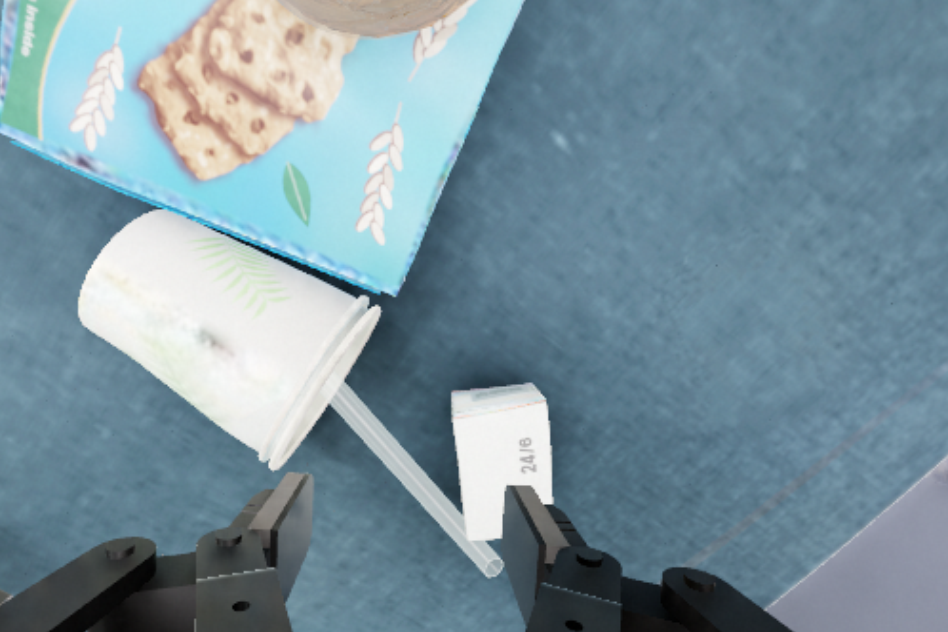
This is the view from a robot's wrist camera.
[request] gripper axis vs the clear straw: inside 0.02 metres? Answer in JSON.
[reply] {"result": false}
[request] What's the along-axis gap between the gripper tips and the paper cup @ (233, 326)? Use m. Roughly is fine. Answer in JSON.
[reply] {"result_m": 0.02}
[request] How far left/right must the TCP travel to sit in line with the white paper cup @ (313, 395)? Use m. Roughly is fine. Answer in JSON. Positive means right.
[reply] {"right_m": -0.03}
[request] 0.2 metres forward along the gripper axis — would that still leave it short of the clear straw? Answer in JSON.
[reply] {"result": false}
